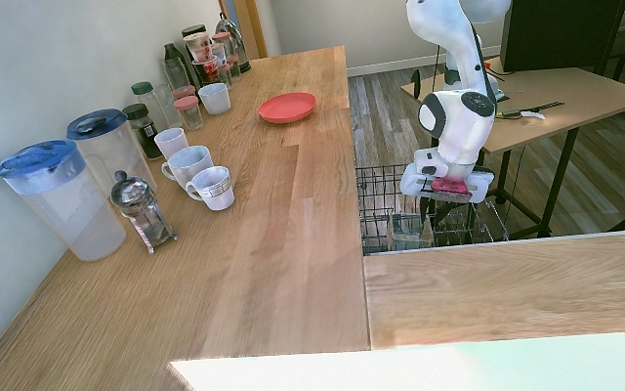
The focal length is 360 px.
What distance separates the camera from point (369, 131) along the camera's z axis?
2.86 meters

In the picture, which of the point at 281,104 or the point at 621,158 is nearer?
the point at 281,104

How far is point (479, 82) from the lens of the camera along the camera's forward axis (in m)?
0.82

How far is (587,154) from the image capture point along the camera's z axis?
2.19 m

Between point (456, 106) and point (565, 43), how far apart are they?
0.97m

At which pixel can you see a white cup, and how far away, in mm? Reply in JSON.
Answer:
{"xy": [215, 196], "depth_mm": 799}

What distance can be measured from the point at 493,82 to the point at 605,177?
1.28 metres

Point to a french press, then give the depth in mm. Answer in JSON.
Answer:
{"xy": [146, 215], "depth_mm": 710}

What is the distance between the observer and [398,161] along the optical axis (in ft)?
8.08

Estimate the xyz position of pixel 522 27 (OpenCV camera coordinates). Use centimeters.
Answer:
(78.9, -62.8, 134.3)

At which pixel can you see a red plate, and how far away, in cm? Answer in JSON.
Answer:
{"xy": [288, 108], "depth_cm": 120.9}

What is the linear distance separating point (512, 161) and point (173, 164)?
210.3 centimetres

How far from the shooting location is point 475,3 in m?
1.05

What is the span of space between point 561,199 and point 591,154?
1.689 feet

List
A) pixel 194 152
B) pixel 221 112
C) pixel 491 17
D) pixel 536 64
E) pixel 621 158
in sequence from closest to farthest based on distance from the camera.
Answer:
pixel 194 152
pixel 491 17
pixel 221 112
pixel 536 64
pixel 621 158

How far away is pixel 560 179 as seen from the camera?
4.922ft

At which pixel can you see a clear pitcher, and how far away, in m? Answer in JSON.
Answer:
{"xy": [61, 191], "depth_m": 0.657}

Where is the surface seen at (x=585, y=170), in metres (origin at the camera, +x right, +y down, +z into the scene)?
(1.584, -0.145, 2.079)

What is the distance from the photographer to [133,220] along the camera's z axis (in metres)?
0.70

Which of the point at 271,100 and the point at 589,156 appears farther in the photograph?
the point at 589,156

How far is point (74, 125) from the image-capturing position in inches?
31.57
